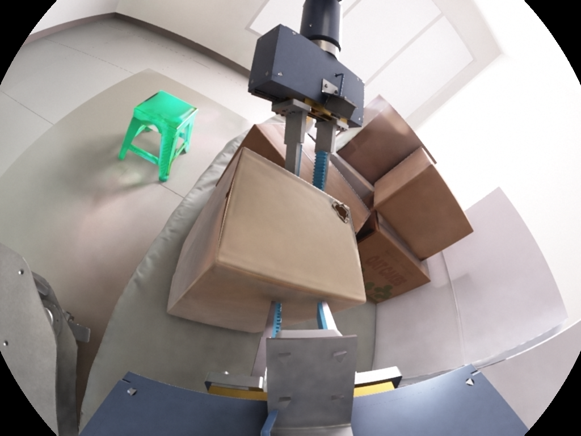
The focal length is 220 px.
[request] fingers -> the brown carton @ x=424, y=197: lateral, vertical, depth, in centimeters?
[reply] 24.5 cm right, 7.6 cm up and 21.3 cm forward
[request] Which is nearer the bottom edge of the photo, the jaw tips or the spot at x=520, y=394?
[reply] the spot at x=520, y=394
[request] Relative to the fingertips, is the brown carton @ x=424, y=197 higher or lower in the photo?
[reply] higher
